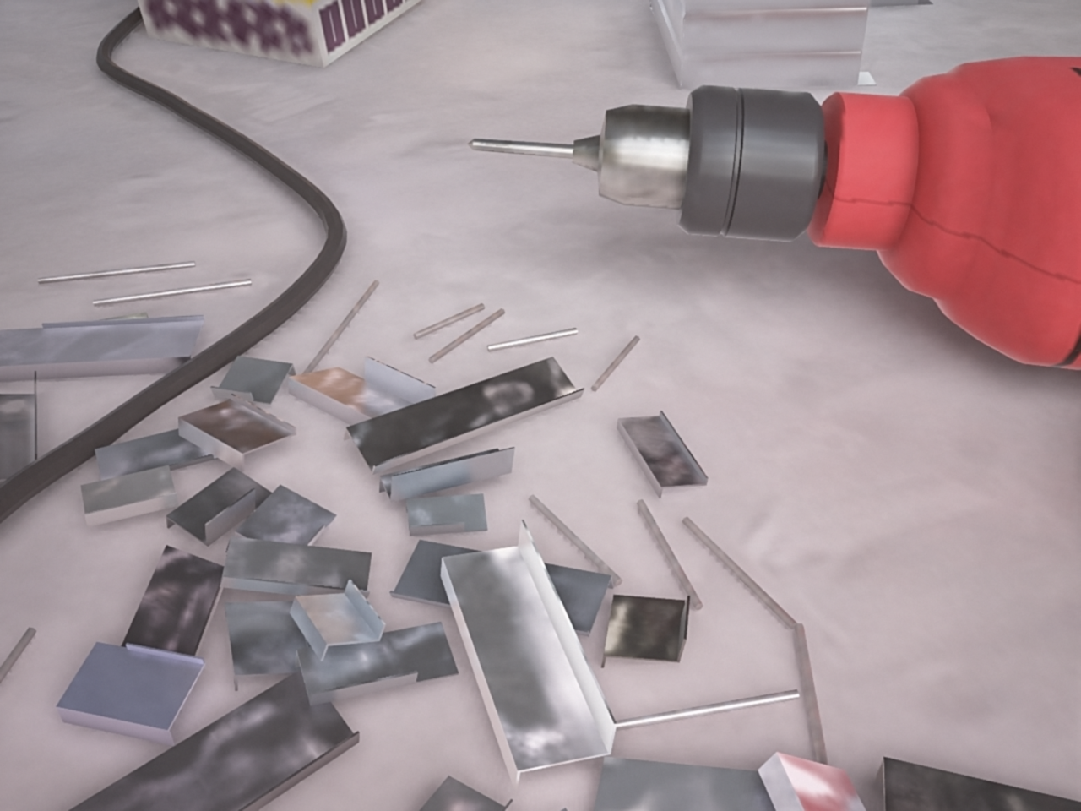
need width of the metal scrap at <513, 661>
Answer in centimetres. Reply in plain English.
The true width of the metal scrap at <513, 661> is 2.0 cm.
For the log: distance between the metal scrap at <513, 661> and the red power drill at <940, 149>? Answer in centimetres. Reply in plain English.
The distance from the metal scrap at <513, 661> to the red power drill at <940, 149> is 16.4 cm.
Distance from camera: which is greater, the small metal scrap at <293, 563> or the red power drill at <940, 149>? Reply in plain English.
Of the small metal scrap at <293, 563> and the red power drill at <940, 149>, the camera is farther from the red power drill.
